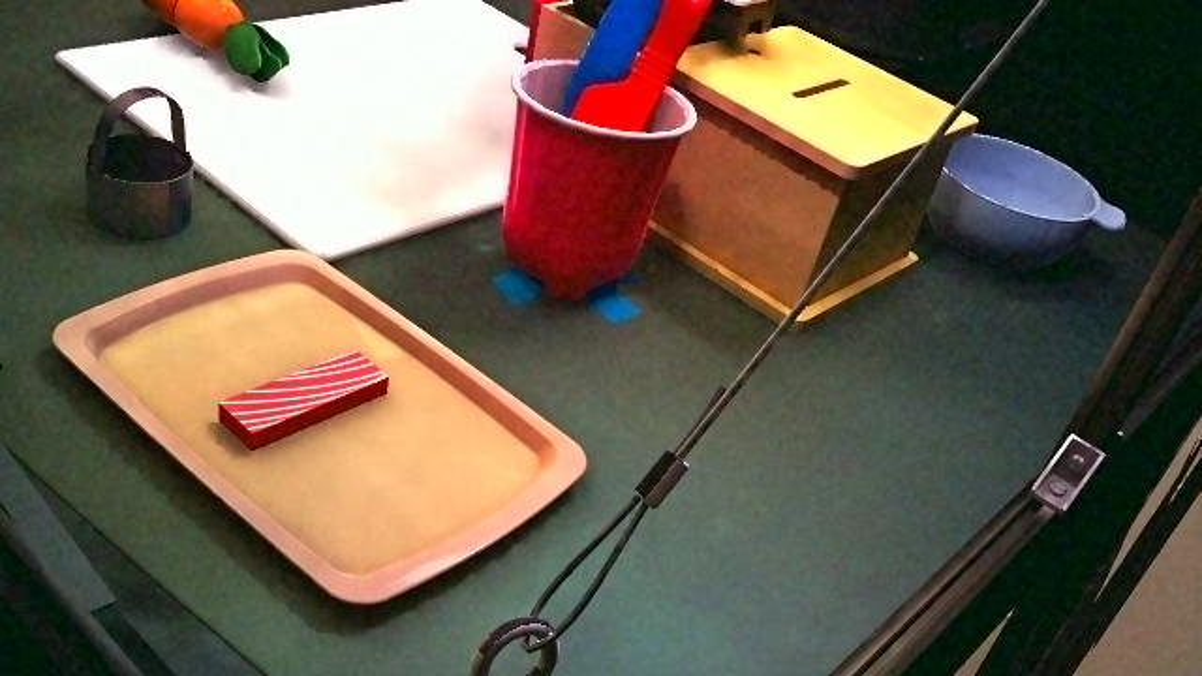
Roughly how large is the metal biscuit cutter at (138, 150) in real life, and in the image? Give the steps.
True size: about 7.8 cm
Endpoints: (138, 88), (138, 239)
Apparent size = 239 - 88 = 151 px
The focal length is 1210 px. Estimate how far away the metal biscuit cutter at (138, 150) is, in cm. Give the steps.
Depth = focal length * true size / apparent size = 1210 * 7.8 / 151 = 62.5 cm
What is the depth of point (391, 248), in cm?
68.5
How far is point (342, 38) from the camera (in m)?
0.892
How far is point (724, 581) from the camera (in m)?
0.527
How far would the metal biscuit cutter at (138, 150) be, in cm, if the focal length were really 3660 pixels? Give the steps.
Depth = focal length * true size / apparent size = 3660 * 7.8 / 151 = 189.1 cm
